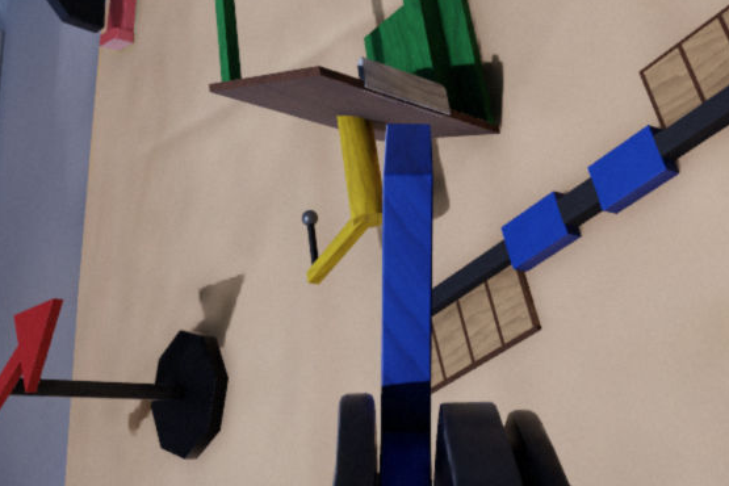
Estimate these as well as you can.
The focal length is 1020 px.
Operator: In the direction the gripper is pointing, how far off is the weather vane at column 191, row 399 in centimetres? Round it. Tell me briefly.
Robot: Something like 24 centimetres.
Operator: By how much, and which way, is the weather vane at column 191, row 399 off to the side of the gripper in centimetres? Round it. Tell me briefly.
Robot: From here, 12 centimetres to the left.
Operator: my fingertips and the toy windmill annex at column 390, row 86: how far apart in centimetres? Round it. Tell me briefly.
Robot: Something like 26 centimetres.
